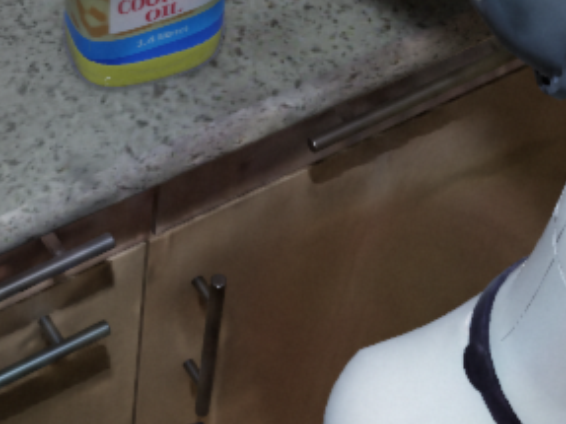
the spot at column 182, row 221 z-depth: 1.8 m.
the drawer at column 56, row 355 camera depth: 1.8 m.
distance camera to the spot at column 466, row 267: 2.2 m.
the spot at column 99, row 50 z-depth: 1.7 m.
est. distance the spot at column 182, row 221 to the spot at column 85, row 174: 0.2 m.
straight-line distance the spot at column 99, row 50 to the drawer at column 56, row 355: 0.3 m.
camera range to the spot at column 519, row 282: 1.1 m.
the spot at column 103, row 365 distance from viewpoint: 1.9 m.
